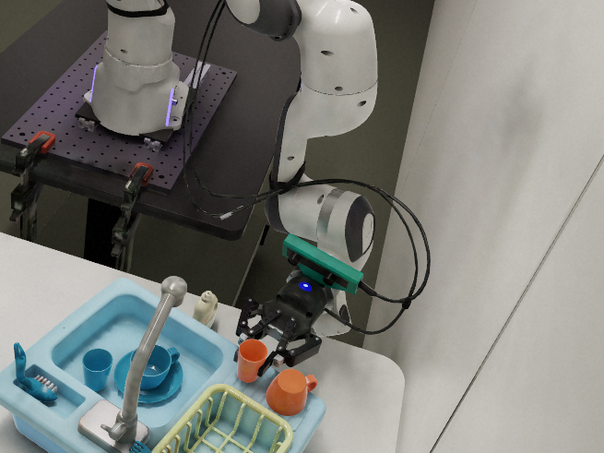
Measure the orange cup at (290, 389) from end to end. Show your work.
Actual size ≈ 6.4 cm
Endpoints: (277, 413), (300, 372)
Size in the image = √((300 − 277)² + (413 − 372)²) = 47 px
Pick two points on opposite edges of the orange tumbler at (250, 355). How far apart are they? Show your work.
Actual size ≈ 6.1 cm
Endpoints: (241, 380), (257, 340)
Size in the image = √((257 − 241)² + (380 − 340)²) = 43 px
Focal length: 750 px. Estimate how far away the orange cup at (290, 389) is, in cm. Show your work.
Distance from the camera = focal length × actual size / size in the image = 750 × 6.4 / 47 = 102.1 cm
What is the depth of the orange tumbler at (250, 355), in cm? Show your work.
Distance from the camera = focal length × actual size / size in the image = 750 × 6.1 / 43 = 106.4 cm
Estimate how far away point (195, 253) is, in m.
2.025
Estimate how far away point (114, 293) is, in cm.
113.7
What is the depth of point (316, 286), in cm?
116.3
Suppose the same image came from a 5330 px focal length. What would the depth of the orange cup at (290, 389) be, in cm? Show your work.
Distance from the camera = focal length × actual size / size in the image = 5330 × 6.4 / 47 = 725.8 cm
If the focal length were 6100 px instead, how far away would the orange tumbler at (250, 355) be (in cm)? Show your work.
Distance from the camera = focal length × actual size / size in the image = 6100 × 6.1 / 43 = 865.3 cm
